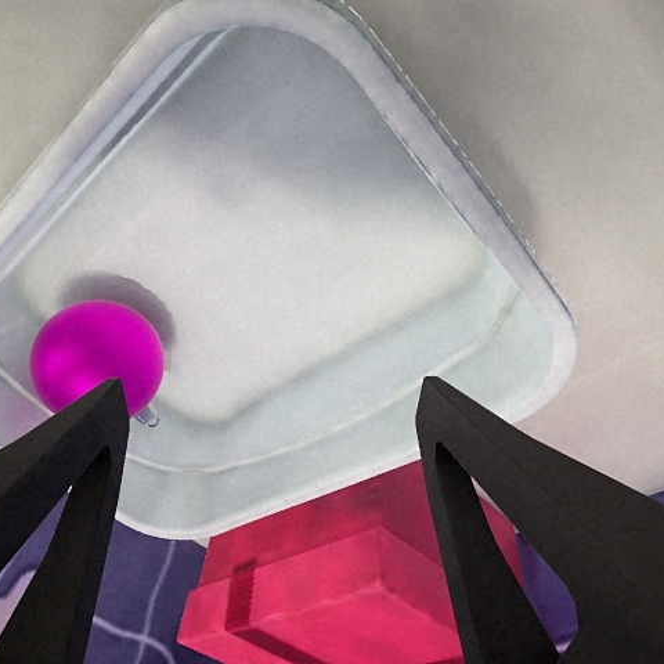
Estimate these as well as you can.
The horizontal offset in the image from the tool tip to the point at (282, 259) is 0.4 centimeters to the right.
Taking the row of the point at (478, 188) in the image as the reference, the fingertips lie below it.
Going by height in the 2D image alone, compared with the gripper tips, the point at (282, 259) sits higher.
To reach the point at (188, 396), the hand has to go left.
